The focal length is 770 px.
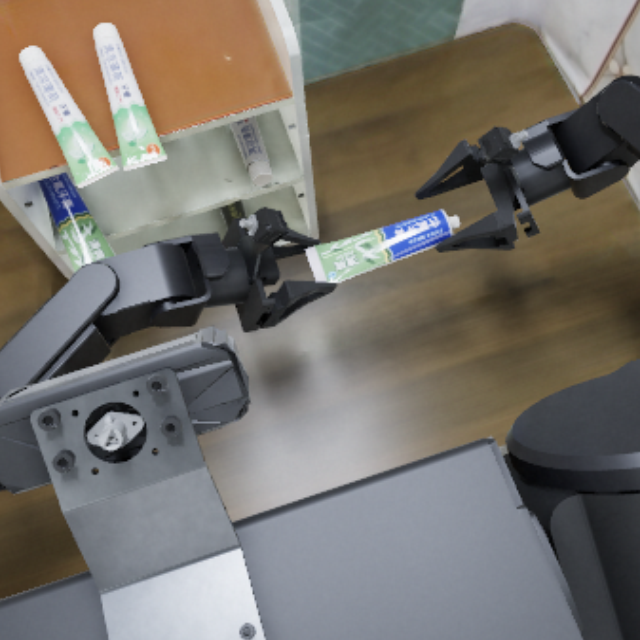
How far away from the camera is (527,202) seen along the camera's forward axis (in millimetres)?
769

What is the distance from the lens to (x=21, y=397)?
0.260 m

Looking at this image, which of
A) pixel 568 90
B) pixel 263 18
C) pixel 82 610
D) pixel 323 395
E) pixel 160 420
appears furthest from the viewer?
pixel 568 90

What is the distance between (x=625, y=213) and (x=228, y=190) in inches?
21.64

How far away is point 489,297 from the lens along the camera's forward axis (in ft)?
3.340

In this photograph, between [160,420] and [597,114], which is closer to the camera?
[160,420]

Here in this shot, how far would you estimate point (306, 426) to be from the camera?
0.966 metres

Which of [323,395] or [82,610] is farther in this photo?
[323,395]

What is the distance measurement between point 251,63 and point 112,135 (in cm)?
16.0

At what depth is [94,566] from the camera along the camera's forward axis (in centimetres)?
27.3

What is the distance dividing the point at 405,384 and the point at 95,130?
0.486 meters

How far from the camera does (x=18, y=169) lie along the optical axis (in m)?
0.740

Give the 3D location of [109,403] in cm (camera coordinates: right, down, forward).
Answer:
(-7.2, 2.8, 26.0)

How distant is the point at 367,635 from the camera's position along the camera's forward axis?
0.899ft

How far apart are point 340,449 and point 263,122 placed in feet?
1.357

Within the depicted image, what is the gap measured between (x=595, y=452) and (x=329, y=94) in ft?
3.081

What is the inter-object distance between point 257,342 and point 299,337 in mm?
55

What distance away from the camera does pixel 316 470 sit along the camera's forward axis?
0.947 metres

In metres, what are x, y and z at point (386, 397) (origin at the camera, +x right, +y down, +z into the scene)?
(0.083, 0.096, 0.976)

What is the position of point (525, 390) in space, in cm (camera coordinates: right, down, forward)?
(25.6, 8.6, 97.2)

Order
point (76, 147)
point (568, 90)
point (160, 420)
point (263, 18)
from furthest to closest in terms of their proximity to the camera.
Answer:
1. point (568, 90)
2. point (263, 18)
3. point (76, 147)
4. point (160, 420)

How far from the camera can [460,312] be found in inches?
39.85

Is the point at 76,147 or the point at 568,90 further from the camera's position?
the point at 568,90
